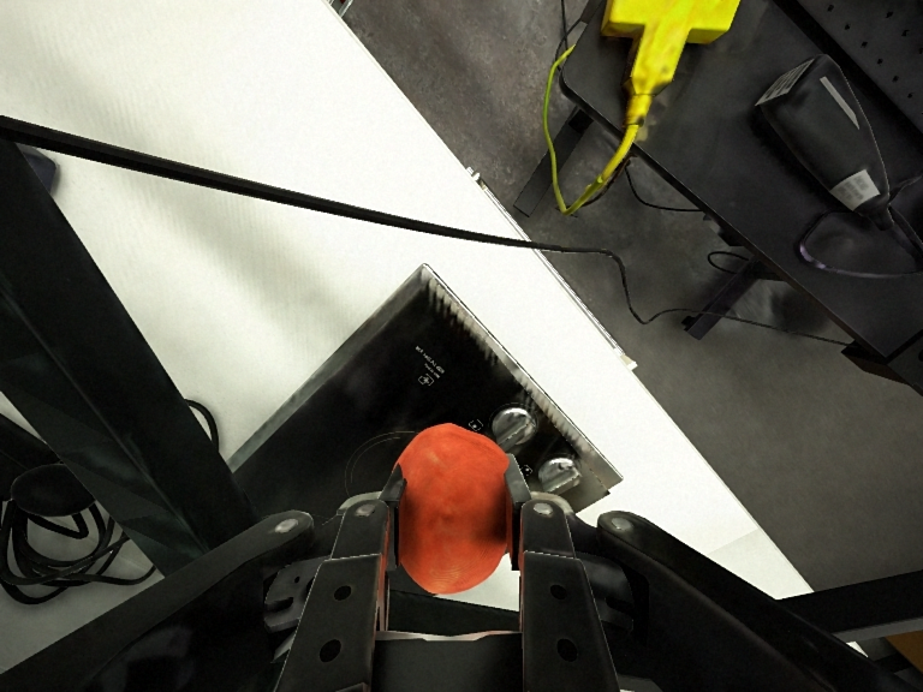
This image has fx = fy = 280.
To line up with the hob knob at (507, 422), the gripper must shift right.
From the lens, the hob knob at (507, 422) is about 270 mm away.
